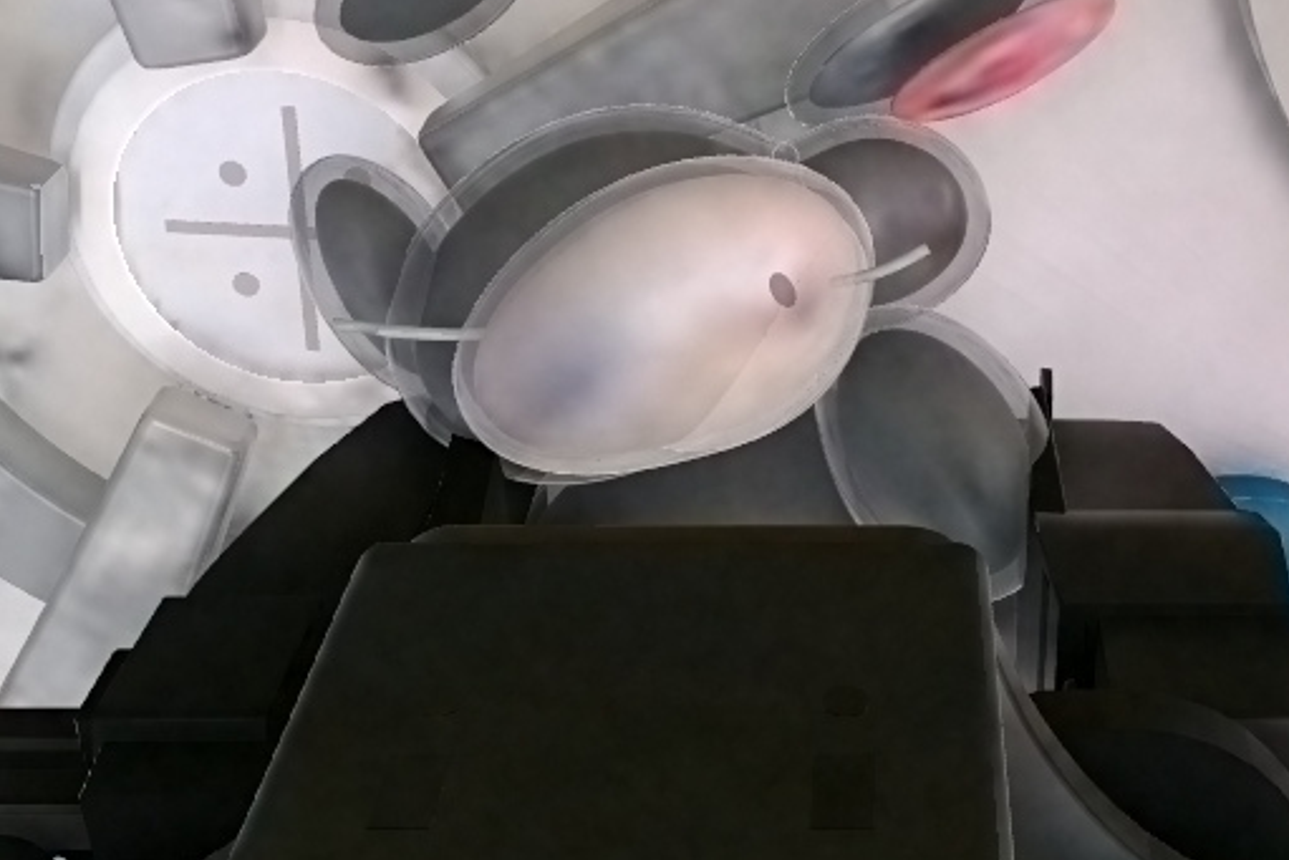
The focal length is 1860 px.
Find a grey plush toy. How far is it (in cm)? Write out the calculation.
Position in the image: (662, 334)
Edges: (293, 187), (956, 289)
Size in pixels = √((956 - 293)² + (289 - 187)²) = 671 px
Physical size ≈ 4.9 cm
Distance from the camera = focal length × physical size / size in pixels = 1860 × 4.9 / 671 = 13.6 cm
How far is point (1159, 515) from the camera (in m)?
0.127
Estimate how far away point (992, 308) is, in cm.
22.0
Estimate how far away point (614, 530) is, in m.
0.085
